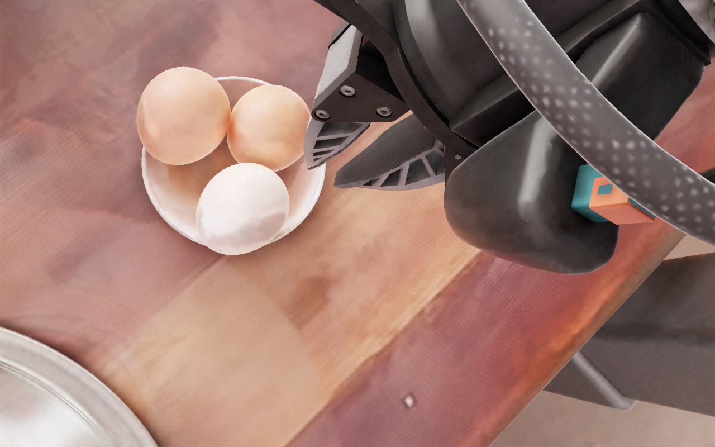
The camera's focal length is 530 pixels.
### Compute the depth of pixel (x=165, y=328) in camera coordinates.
Approx. 324 mm.

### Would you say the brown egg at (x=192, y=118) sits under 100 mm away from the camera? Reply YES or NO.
NO.

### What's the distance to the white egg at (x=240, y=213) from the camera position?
Approx. 273 mm.

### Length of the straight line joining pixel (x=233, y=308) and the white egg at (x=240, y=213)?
Approx. 84 mm.

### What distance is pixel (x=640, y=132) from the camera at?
Approx. 75 mm.

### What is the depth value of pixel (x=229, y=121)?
Approx. 294 mm.

